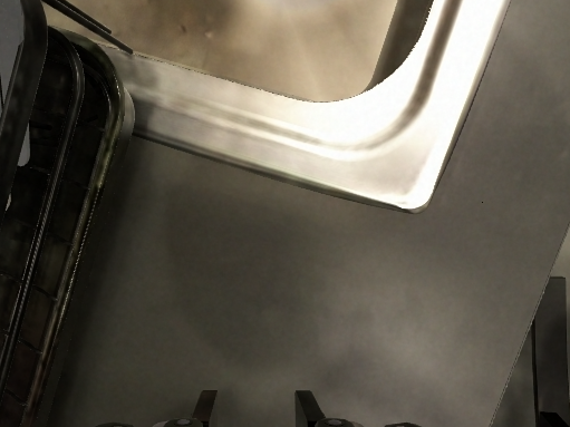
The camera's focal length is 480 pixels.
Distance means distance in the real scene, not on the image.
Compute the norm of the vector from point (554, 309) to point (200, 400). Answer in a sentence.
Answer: The distance separating point (554, 309) and point (200, 400) is roughly 98.3 cm.
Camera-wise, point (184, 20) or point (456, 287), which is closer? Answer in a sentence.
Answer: In this photo, of point (184, 20) and point (456, 287), the one closer to the camera is point (456, 287).
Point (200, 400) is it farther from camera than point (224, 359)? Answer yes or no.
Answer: No
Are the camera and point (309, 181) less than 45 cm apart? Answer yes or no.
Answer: Yes
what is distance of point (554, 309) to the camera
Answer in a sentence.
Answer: The estimated depth of point (554, 309) from the camera is 97.2 cm.
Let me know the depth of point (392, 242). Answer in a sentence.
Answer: Looking through the camera, point (392, 242) is about 24.0 cm away.
